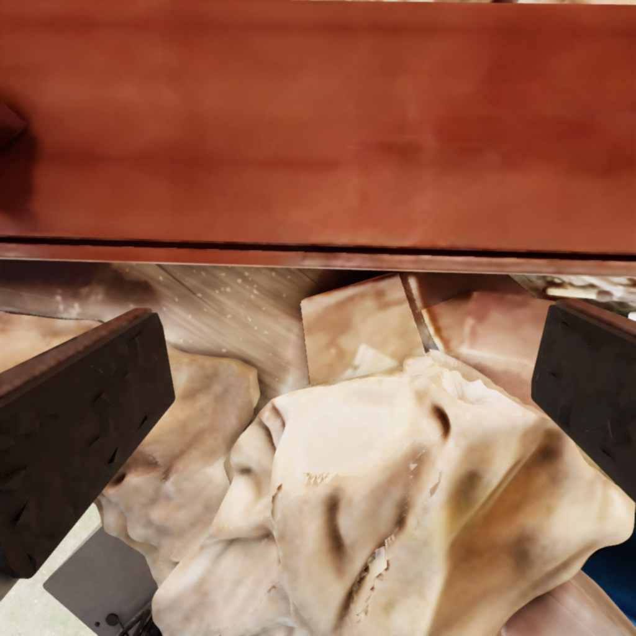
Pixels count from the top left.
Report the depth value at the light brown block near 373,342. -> I'd say 18.5 centimetres.
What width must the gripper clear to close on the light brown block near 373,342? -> 6.2 centimetres or so.
